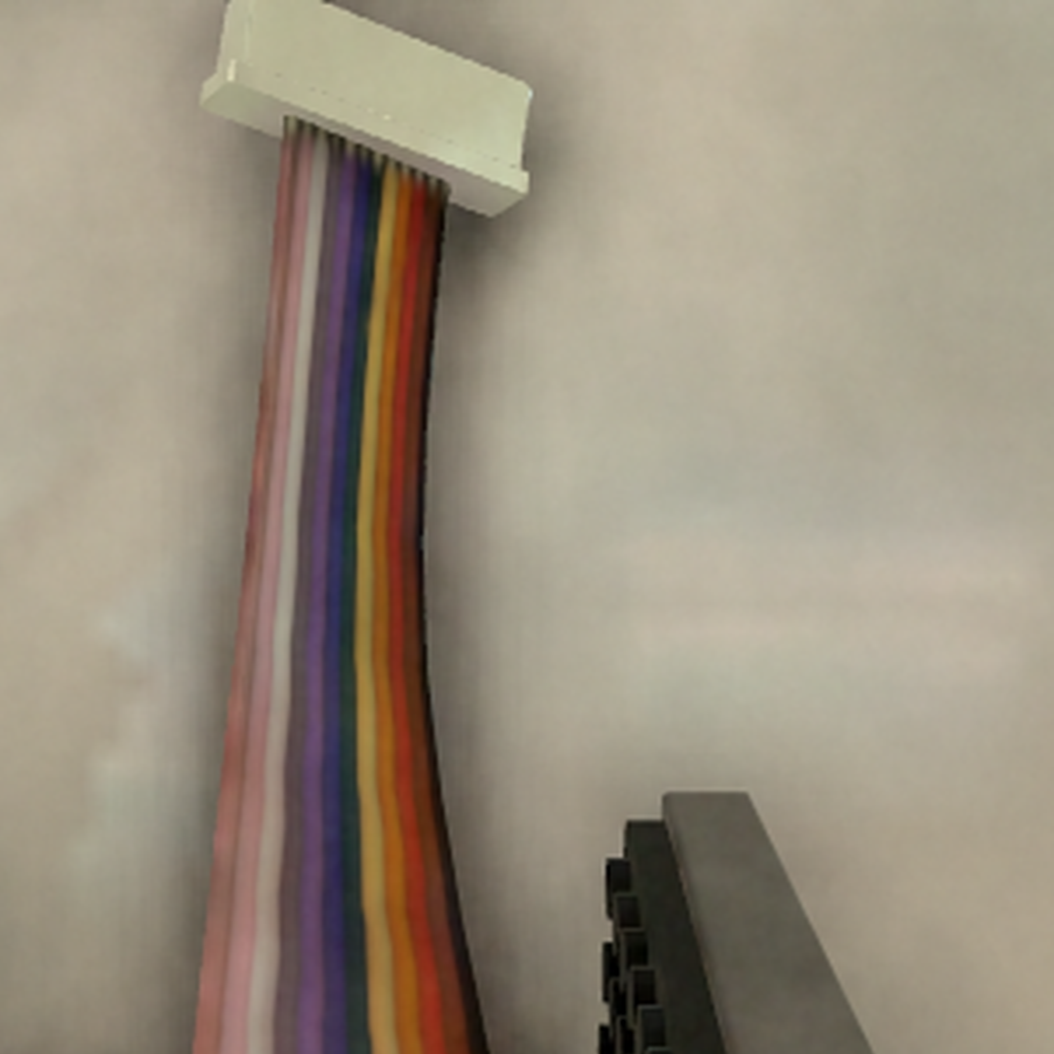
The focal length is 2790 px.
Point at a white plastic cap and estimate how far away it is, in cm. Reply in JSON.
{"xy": [432, 120], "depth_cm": 18.2}
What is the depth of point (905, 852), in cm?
17.6
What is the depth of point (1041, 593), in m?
0.18
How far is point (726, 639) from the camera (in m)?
0.18
